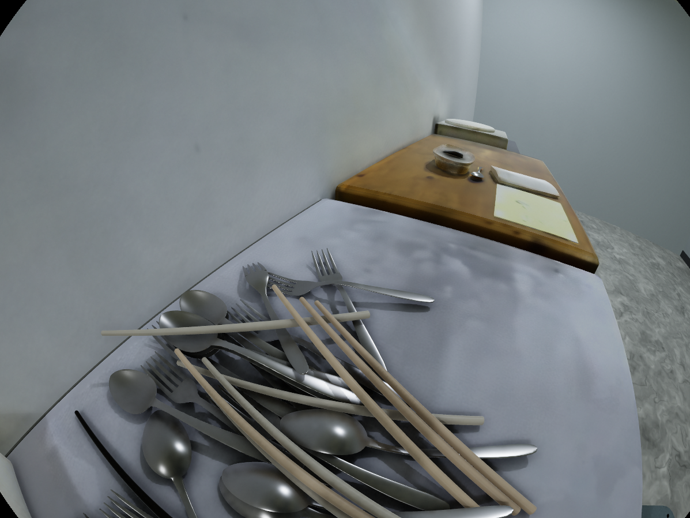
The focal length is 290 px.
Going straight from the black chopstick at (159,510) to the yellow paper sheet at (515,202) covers 668 mm.
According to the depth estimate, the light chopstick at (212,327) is 209 mm from the camera.
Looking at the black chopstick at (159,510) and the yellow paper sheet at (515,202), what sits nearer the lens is the black chopstick.
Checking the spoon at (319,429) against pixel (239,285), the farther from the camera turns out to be pixel (239,285).
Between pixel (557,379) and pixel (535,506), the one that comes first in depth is pixel (535,506).
